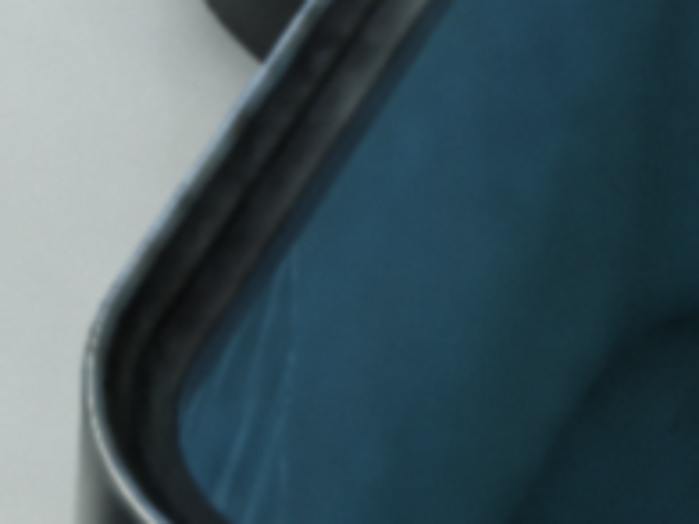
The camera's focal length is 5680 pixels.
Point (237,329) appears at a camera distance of 72.4 cm.
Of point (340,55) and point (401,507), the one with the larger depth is point (401,507).
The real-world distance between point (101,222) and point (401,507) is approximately 14.0 cm.
